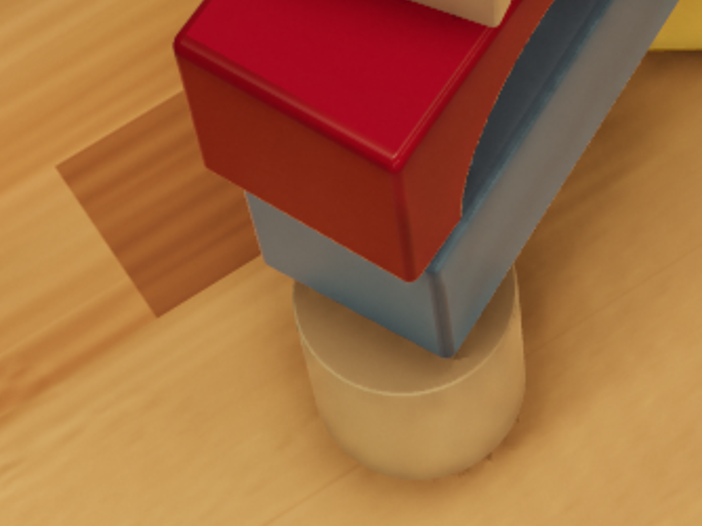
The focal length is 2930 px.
<question>Please tell me the depth of the spot at pixel (316, 133) as seen from the camera. I need it in cm. A rough figure will do. Number only.</question>
<answer>30</answer>
<question>Please tell me the depth of the red arch block at (349, 102) as seen from the camera. I need it in cm. A rough figure will do. Number only.</question>
<answer>30</answer>
<question>Please tell me the depth of the spot at pixel (87, 209) as seen from the camera. I need it in cm. A rough figure will do. Number only.</question>
<answer>40</answer>
<question>Please tell me the depth of the spot at pixel (270, 207) as seen from the camera. I need it in cm. A rough figure will do. Number only.</question>
<answer>34</answer>
<question>Please tell me the depth of the spot at pixel (604, 253) as seen from the camera. I need it in cm. A rough figure will do. Number only.</question>
<answer>39</answer>
<question>Please tell me the depth of the spot at pixel (99, 426) as seen from the camera. I need it in cm. A rough figure will do. Number only.</question>
<answer>39</answer>
<question>Let me know the depth of the spot at pixel (551, 137). I need it in cm. A rough figure will do. Number only.</question>
<answer>35</answer>
